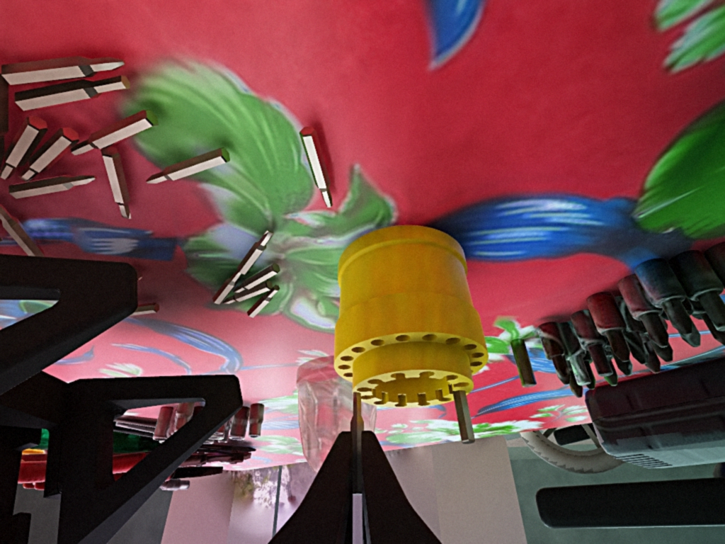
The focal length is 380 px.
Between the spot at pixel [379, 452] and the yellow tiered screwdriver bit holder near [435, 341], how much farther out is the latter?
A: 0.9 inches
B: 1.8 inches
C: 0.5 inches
A: 0.9 inches
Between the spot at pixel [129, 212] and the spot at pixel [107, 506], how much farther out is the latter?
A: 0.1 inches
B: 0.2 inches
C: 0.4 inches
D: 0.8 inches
D: 0.8 inches
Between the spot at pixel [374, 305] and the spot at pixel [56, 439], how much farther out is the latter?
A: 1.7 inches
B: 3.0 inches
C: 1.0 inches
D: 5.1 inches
A: 1.7 inches
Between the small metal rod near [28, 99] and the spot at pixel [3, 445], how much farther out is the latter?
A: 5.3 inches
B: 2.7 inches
B: 2.7 inches
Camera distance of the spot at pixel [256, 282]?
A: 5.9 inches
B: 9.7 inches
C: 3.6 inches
A: 5.9 inches
